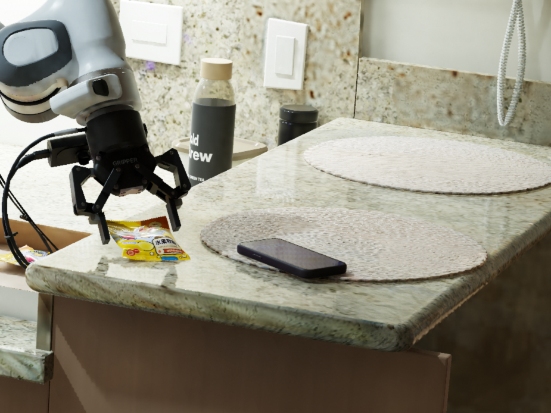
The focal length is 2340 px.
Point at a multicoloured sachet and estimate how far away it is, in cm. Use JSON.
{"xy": [154, 241], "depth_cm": 299.0}
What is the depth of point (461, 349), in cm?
402.0
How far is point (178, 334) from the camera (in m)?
2.890
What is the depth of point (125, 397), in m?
2.936
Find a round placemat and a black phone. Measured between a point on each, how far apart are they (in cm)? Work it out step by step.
Round placemat: pixel (391, 237), depth ≈ 316.3 cm
Black phone: pixel (307, 265), depth ≈ 293.5 cm
Offset in the image plane ≈ 12.1 cm
Depth offset = 316.3 - 293.5 = 22.8 cm
Straight-line distance = √(offset in the image plane² + depth offset²) = √(12.1² + 22.8²) = 25.8 cm
